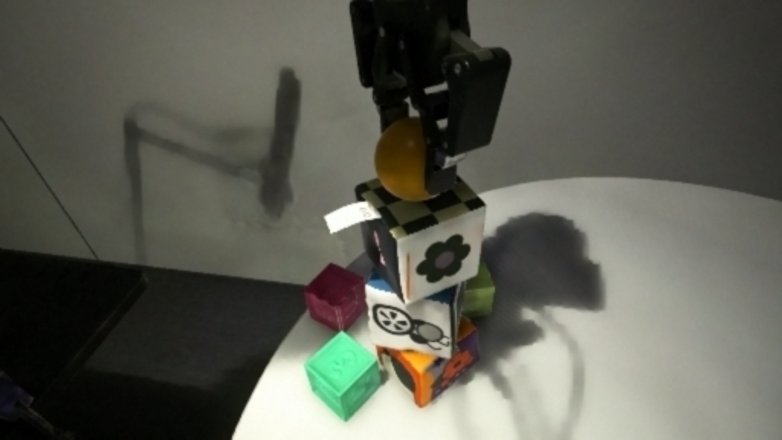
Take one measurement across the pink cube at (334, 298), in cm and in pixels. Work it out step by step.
Physical span ≈ 7.9 cm
Edge pixels: (316, 320), (356, 273)
Span in the image = √((356 - 316)² + (320 - 273)²) = 62 px
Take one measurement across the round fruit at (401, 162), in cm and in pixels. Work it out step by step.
Physical span ≈ 5.5 cm
Edge pixels: (394, 122), (408, 199)
Span in the image = √((408 - 394)² + (199 - 122)²) = 78 px
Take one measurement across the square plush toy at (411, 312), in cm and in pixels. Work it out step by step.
Physical span ≈ 8.6 cm
Edge pixels: (366, 305), (459, 320)
Span in the image = √((459 - 366)² + (320 - 305)²) = 94 px
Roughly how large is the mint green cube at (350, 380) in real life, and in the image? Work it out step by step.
Physical span ≈ 7.5 cm
Edge pixels: (320, 350), (368, 398)
Span in the image = √((368 - 320)² + (398 - 350)²) = 68 px
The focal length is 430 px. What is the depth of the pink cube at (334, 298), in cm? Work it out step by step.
Depth = focal length · physical span / span in the image = 430 · 7.9 / 62 = 54.8 cm
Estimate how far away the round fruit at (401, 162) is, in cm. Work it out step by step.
Depth = focal length · physical span / span in the image = 430 · 5.5 / 78 = 30.3 cm
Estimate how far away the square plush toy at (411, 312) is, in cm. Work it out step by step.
Depth = focal length · physical span / span in the image = 430 · 8.6 / 94 = 39.3 cm
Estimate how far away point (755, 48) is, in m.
0.820
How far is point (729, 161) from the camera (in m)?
0.968
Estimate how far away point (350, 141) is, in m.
1.136
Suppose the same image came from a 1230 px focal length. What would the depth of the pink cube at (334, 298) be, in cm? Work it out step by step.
Depth = focal length · physical span / span in the image = 1230 · 7.9 / 62 = 156.7 cm
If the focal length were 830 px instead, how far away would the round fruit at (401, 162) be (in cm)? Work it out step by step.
Depth = focal length · physical span / span in the image = 830 · 5.5 / 78 = 58.5 cm
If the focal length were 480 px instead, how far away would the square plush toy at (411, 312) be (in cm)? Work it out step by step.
Depth = focal length · physical span / span in the image = 480 · 8.6 / 94 = 43.9 cm
